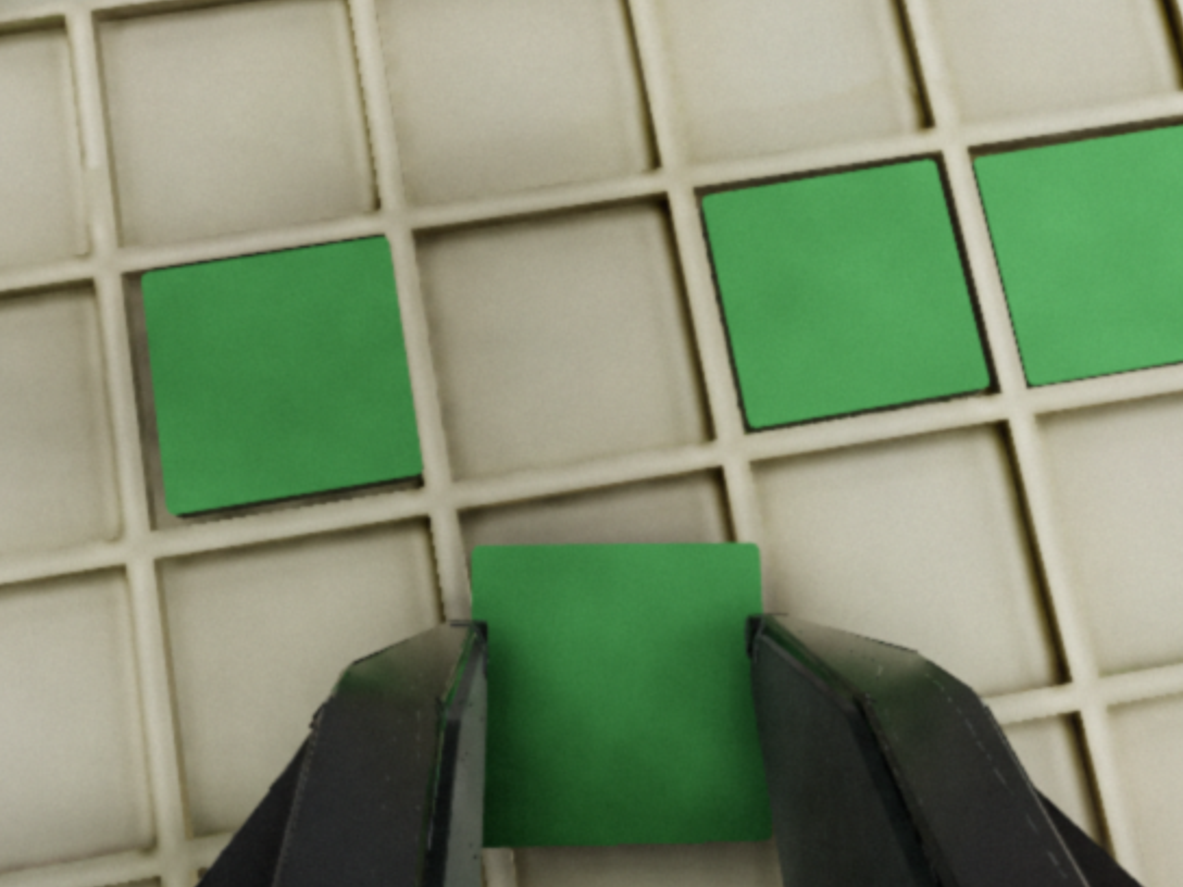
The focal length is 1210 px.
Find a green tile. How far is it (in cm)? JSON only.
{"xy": [1136, 296], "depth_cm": 12.2}
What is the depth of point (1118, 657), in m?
0.119
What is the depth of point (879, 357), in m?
0.120
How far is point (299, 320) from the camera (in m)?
0.119
